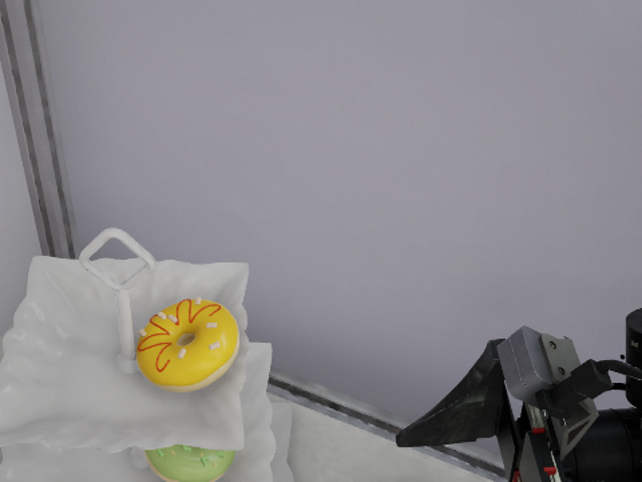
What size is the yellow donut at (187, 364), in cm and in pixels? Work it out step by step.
Actual size ≈ 6.5 cm
Opposite edges: (151, 382), (225, 308)
Apparent size = √((225 - 151)² + (382 - 308)²) = 105 px
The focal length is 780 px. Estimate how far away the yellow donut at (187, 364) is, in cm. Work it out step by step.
Distance from the camera = focal length × actual size / apparent size = 780 × 6.5 / 105 = 48.3 cm
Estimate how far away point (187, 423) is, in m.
0.473
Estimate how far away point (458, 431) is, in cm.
59.3
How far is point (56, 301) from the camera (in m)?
0.532
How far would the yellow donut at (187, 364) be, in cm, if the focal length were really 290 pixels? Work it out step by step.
Distance from the camera = focal length × actual size / apparent size = 290 × 6.5 / 105 = 18.0 cm
